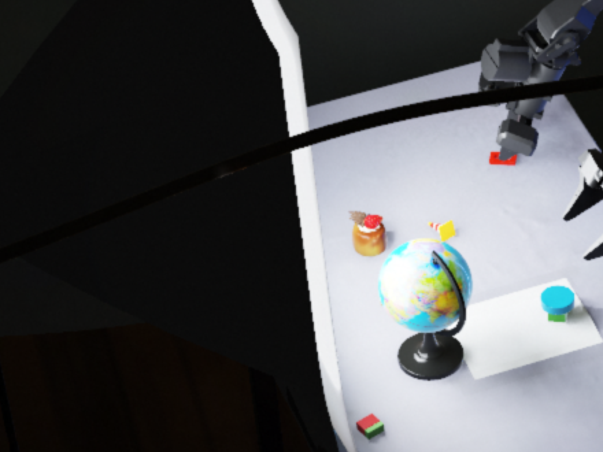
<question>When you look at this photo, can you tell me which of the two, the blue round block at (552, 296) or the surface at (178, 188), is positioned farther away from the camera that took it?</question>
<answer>It would be the blue round block at (552, 296).</answer>
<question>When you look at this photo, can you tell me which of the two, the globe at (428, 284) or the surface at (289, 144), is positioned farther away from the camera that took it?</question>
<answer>It would be the globe at (428, 284).</answer>
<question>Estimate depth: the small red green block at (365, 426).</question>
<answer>Roughly 13.3ft from the viewpoint.</answer>
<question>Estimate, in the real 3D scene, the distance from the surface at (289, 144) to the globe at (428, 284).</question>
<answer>3.7ft</answer>
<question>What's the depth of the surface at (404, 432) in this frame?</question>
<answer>The surface at (404, 432) sits about 13.3ft away.</answer>
